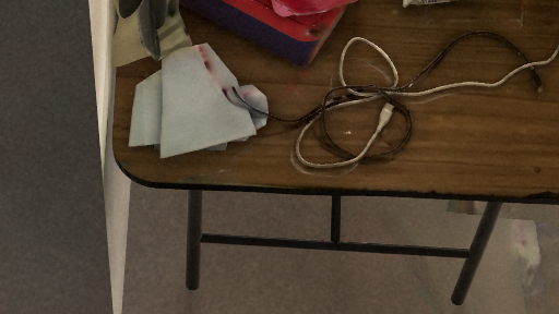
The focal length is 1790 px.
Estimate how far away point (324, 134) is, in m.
2.291
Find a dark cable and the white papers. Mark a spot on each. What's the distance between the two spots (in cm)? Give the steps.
Dark cable: at (373, 156), depth ≈ 227.1 cm
White papers: at (201, 84), depth ≈ 226.6 cm
Difference across the image ≈ 23.7 cm
Depth difference = 227.1 - 226.6 = 0.5 cm
Straight-line distance = √(difference across the image² + depth difference²) = √(23.7² + 0.5²) = 23.7 cm
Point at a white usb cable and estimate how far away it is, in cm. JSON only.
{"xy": [385, 116], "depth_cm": 229.8}
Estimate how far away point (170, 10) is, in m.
2.267
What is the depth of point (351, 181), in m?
2.264
